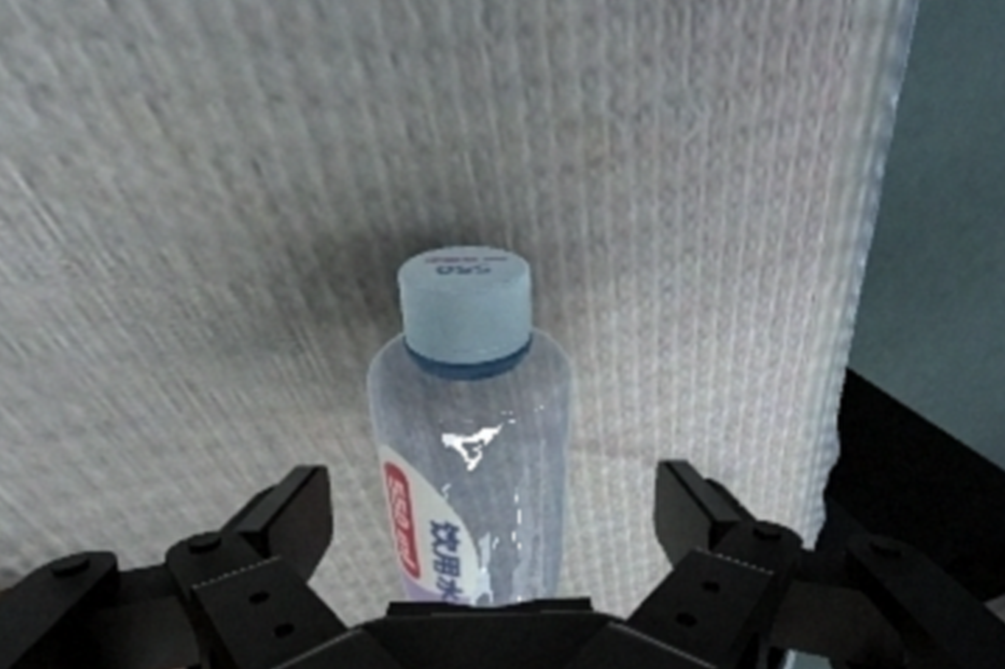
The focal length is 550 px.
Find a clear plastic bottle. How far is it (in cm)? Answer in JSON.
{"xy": [438, 426], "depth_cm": 12.8}
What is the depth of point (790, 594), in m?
0.095
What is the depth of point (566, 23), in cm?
13.8
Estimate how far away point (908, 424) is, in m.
0.524
